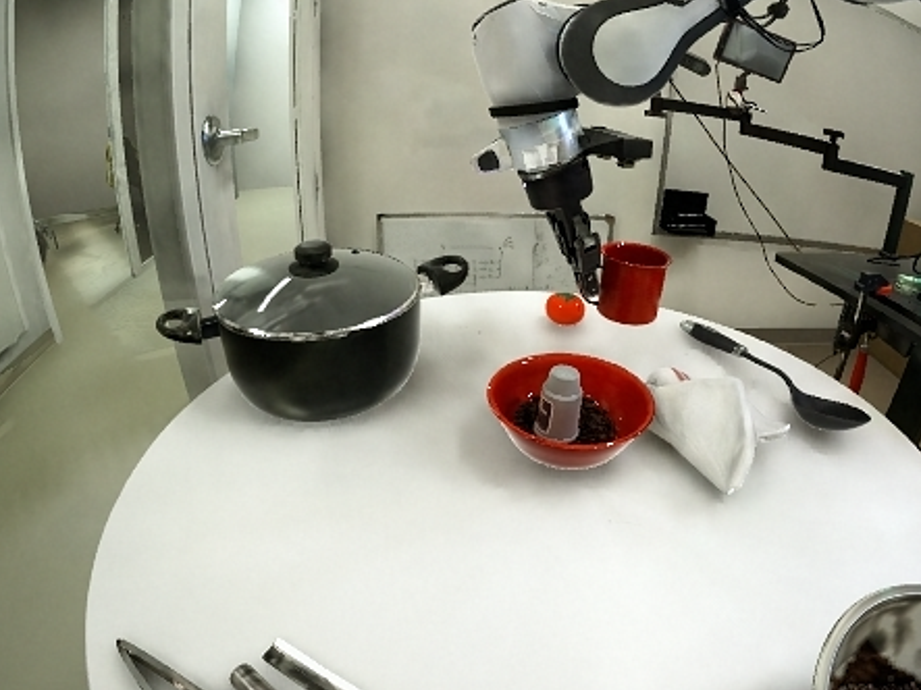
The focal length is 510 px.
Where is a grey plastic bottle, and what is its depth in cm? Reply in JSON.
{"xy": [549, 425], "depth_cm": 48.7}
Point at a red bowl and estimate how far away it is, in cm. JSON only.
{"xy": [620, 397], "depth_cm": 53.4}
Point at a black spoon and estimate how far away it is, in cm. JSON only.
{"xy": [824, 416], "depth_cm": 50.4}
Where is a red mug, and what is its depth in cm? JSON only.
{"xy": [626, 292], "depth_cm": 59.9}
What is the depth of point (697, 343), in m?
0.725
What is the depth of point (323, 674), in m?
0.274
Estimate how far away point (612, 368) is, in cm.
54.3
